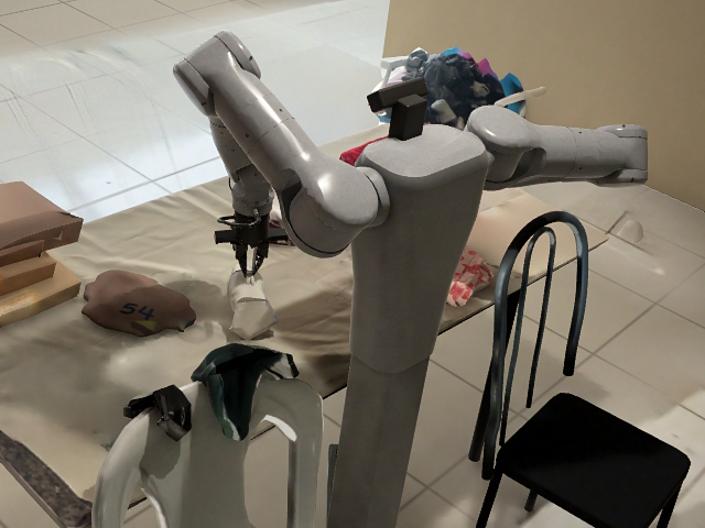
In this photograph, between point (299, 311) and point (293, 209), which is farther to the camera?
point (299, 311)

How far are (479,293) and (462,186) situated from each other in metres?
0.661

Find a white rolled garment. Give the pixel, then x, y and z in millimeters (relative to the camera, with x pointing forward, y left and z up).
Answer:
(251, 311), at (2001, 198, -94)

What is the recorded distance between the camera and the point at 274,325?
2.084 m

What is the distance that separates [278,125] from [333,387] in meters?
0.611

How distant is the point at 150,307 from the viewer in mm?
2038

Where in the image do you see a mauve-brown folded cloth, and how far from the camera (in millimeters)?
(50, 222), 1980 millimeters

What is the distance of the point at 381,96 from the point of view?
160.4 cm

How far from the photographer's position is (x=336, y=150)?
2.771 meters

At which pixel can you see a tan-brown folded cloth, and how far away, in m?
[12, 274], 1.965 m

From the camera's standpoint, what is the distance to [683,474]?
2.338 metres

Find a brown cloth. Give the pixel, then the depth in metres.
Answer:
[106,296], 2.060 metres

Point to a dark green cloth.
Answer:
(235, 369)

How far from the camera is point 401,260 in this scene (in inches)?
64.46

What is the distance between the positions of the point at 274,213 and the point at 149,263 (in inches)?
12.53

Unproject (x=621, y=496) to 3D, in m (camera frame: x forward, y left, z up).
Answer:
(2.255, -0.597, -0.516)

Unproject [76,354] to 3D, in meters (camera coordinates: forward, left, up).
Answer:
(1.939, 0.526, -0.173)

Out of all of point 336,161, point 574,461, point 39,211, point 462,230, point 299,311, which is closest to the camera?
point 336,161

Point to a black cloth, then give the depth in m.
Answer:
(172, 404), 1.595 m

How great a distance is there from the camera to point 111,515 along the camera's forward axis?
1522mm

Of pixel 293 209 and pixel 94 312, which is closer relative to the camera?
pixel 293 209

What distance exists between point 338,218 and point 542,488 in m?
1.058

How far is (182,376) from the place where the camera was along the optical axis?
75.58 inches
